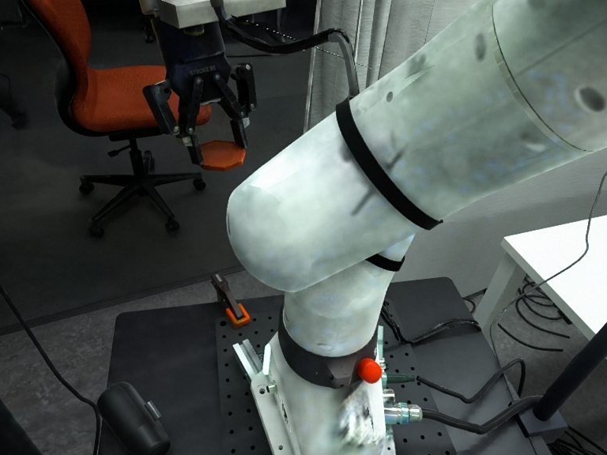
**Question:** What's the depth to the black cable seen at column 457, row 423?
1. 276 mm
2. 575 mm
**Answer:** 2

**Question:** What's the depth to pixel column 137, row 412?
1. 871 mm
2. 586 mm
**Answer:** 2

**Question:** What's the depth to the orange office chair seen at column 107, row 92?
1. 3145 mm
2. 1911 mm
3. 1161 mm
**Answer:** 2

